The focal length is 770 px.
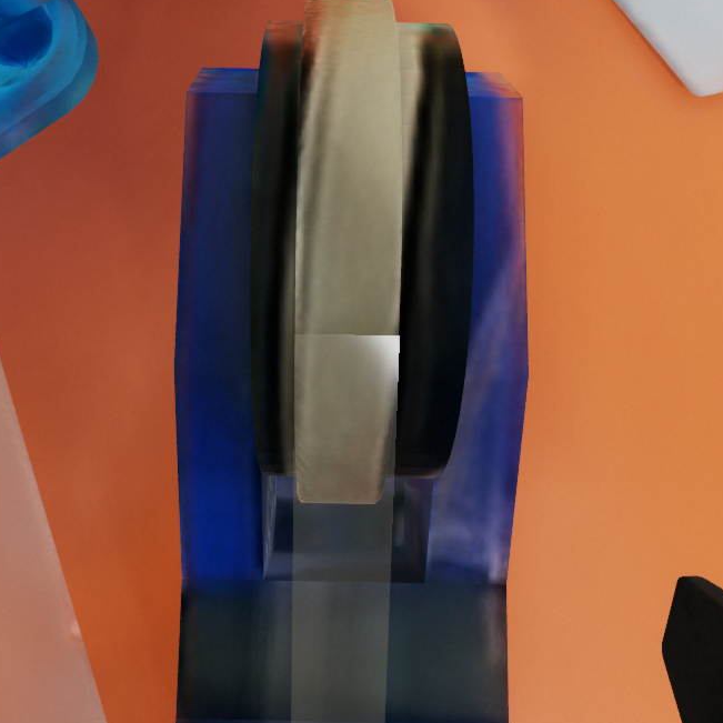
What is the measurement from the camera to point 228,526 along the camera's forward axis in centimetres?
13.6

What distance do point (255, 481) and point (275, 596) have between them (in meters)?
0.024

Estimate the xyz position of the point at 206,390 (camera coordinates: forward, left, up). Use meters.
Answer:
(0.123, 0.025, -0.004)

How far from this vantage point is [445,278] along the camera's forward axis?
0.093 m

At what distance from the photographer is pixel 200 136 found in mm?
123

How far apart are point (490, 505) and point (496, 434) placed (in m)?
0.014

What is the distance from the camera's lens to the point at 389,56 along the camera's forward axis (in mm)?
93

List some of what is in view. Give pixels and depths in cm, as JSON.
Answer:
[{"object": "tape roll", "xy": [387, 113], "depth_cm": 9.0}]

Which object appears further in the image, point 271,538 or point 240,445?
point 271,538

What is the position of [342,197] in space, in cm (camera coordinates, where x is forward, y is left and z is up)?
(8.8, 0.2, 1.9)

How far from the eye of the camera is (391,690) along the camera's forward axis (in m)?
0.143

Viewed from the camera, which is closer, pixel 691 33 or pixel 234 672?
pixel 234 672

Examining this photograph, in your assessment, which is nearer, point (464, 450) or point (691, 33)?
point (464, 450)

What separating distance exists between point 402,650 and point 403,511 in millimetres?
40

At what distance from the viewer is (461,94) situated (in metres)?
0.096

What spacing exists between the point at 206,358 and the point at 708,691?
8.1 centimetres

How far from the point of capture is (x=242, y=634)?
14.2cm

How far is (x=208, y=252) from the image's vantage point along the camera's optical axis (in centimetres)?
12.2
